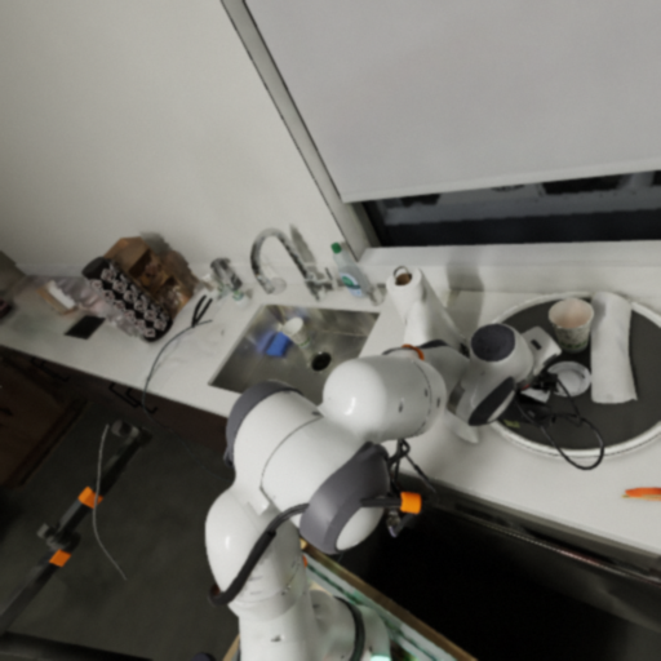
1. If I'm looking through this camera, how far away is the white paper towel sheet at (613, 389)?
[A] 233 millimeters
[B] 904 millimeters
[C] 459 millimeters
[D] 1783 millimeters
[B]
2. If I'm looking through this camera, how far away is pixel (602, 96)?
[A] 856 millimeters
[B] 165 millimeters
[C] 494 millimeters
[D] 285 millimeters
[A]
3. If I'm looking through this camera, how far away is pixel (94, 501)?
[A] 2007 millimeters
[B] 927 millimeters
[B]
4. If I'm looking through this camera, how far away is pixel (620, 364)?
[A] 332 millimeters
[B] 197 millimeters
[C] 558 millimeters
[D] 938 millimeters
[D]
